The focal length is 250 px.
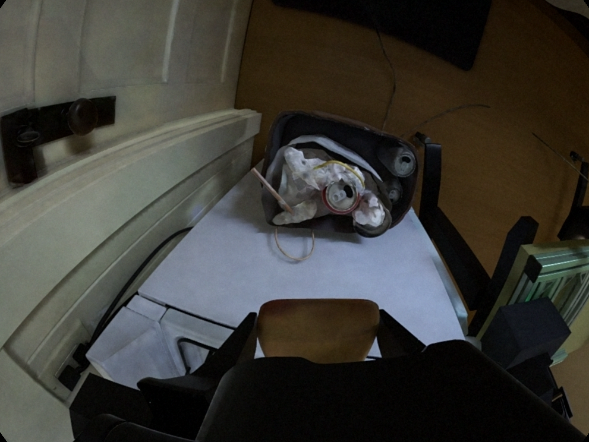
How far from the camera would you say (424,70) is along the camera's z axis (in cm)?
81.7

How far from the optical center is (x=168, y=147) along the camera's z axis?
0.41 meters

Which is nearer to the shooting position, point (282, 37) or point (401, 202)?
point (401, 202)

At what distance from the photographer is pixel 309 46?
0.84 meters

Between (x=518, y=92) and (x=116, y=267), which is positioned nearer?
(x=116, y=267)

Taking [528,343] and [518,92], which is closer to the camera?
[528,343]

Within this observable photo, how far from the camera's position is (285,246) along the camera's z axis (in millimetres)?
490

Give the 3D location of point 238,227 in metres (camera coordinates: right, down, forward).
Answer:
(-0.119, 0.013, 0.516)

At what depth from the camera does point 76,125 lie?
0.24 meters

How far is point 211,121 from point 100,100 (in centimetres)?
34.6

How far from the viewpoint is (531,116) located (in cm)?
77.6

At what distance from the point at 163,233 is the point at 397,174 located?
1.712 feet

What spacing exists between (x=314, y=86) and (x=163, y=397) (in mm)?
1065

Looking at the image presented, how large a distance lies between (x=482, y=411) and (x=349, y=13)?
1.14 meters

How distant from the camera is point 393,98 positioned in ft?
2.95

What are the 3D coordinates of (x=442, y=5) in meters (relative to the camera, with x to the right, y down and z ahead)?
(0.625, -0.910, 0.642)

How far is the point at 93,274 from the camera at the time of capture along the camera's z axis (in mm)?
287
